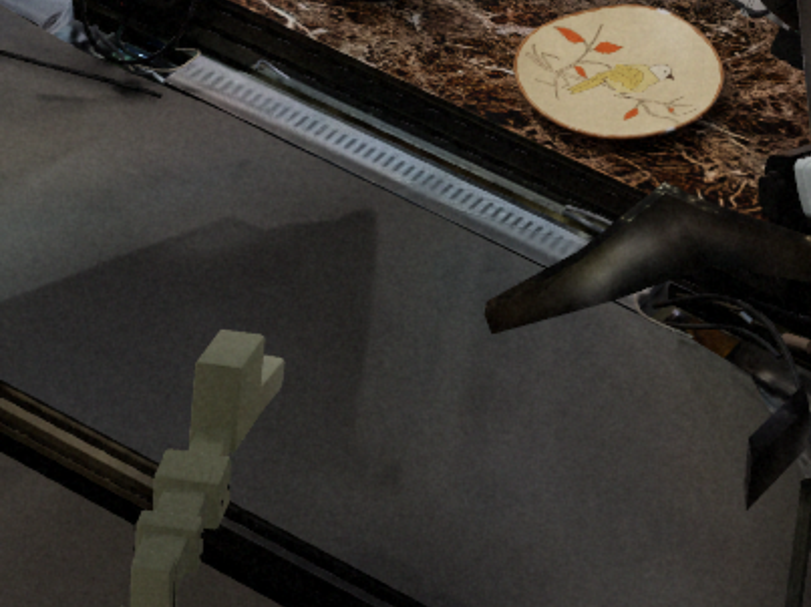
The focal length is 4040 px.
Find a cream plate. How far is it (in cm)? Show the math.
Pixel: (602, 63)
Opposite edges: (513, 71), (723, 71)
Span in the image = 723 - 513 = 210 px
Physical span: about 19.6 cm
Distance = focal length * physical span / span in the image = 4040 * 19.6 / 210 = 377.1 cm
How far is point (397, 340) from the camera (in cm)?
348.4
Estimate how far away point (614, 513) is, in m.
3.331
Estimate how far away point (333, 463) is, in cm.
336.4
